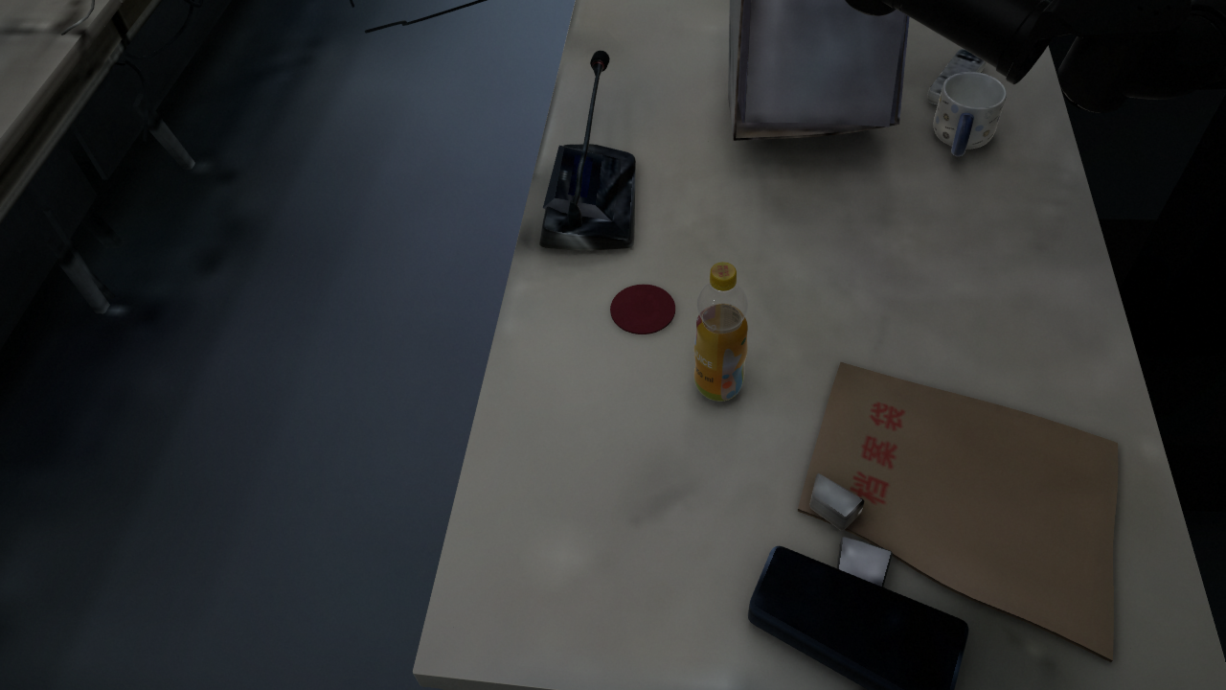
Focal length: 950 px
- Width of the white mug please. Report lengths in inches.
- 3.7 inches
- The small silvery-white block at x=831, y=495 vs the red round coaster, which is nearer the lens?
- the small silvery-white block
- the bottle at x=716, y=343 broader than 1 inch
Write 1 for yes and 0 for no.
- 1
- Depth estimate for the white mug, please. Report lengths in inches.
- 56.0 inches
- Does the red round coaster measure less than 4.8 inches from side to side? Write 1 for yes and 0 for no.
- 1
